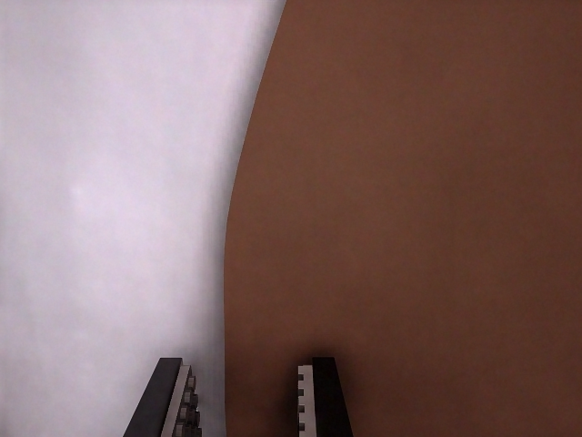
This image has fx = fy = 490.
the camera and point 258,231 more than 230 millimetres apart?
no
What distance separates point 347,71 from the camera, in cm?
8.3 centimetres
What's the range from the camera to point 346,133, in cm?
8.8 centimetres
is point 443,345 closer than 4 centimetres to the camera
no
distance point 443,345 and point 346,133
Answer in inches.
2.1 inches
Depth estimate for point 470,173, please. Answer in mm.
90 millimetres
